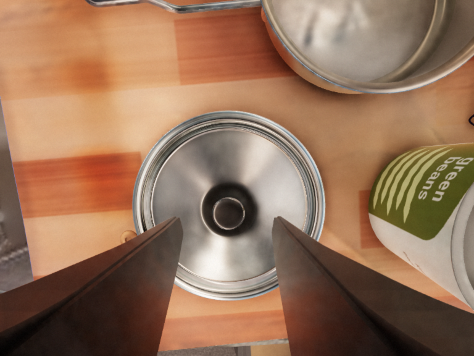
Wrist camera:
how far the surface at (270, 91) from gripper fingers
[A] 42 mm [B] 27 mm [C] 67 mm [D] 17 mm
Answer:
[C]
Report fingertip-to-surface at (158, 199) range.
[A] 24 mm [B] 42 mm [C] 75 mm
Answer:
[B]
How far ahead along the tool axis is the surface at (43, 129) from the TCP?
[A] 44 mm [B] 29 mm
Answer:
[A]
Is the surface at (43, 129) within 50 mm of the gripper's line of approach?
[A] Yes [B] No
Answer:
[B]
